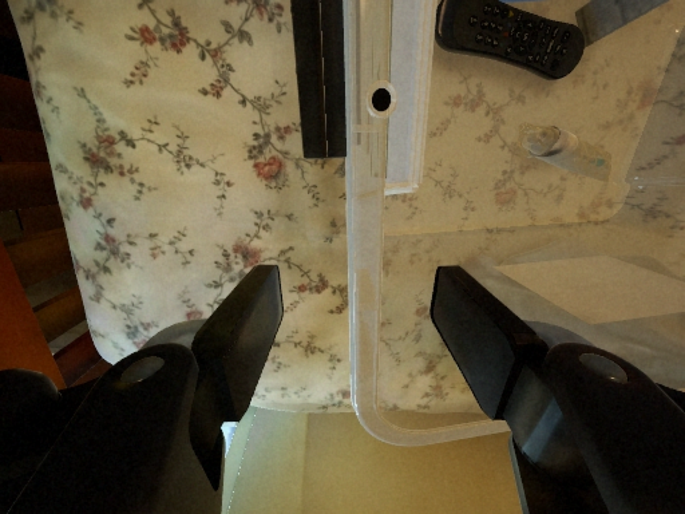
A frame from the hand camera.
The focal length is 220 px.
Operator: Say whether the translucent cylinder at pixel x=539, y=143 sits closer to the lens than the black remote control at pixel x=490, y=36 does. (Y/N)
Robot: N
Operator: Need depth of the spot at x=272, y=289 from the camera. I need it in metres.
Robot: 0.070 metres
Operator: Which is closer to the camera if you compare the spot at x=105, y=253 and the spot at x=159, y=56?
Robot: the spot at x=159, y=56
Operator: Seen from the camera, which is farther off, the spot at x=67, y=267 or the spot at x=54, y=110?
Robot: the spot at x=67, y=267
Operator: Given 0.1 metres, is the spot at x=101, y=54 nearer the camera than that? (Y/N)
Robot: N
Operator: camera to the spot at x=261, y=234 distance pls
I need it in metres.
Robot: 0.308 metres
Operator: How much distance lies between the translucent cylinder at pixel x=539, y=143 and the black remote control at pixel x=490, y=36, point to point? I need it in metres.
Robot: 0.142 metres
